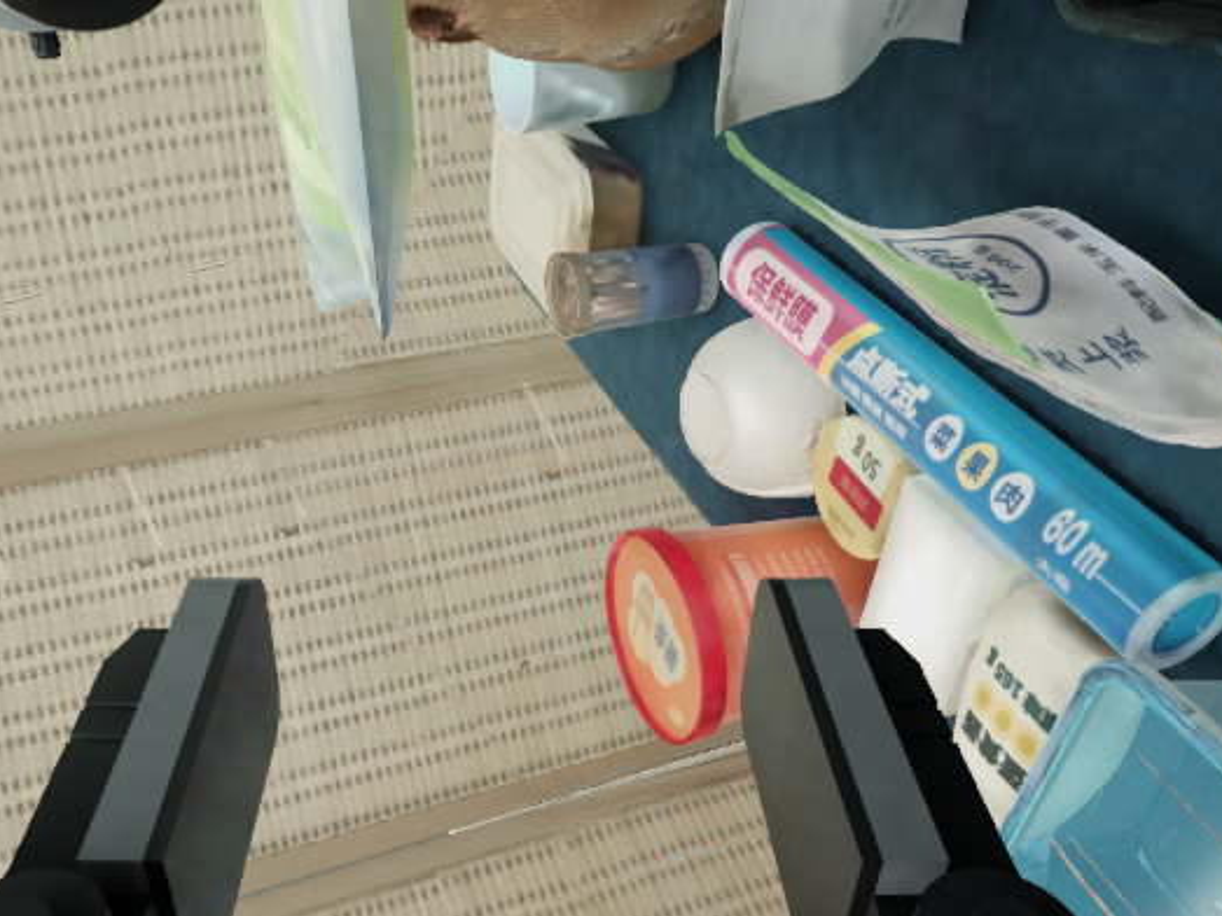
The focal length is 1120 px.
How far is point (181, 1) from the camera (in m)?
1.04
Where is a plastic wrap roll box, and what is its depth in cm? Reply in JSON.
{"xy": [1033, 491], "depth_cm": 42.0}
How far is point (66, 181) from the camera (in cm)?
106.5
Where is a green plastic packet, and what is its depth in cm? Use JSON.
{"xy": [351, 246], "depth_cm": 24.3}
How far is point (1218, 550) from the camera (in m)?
0.40
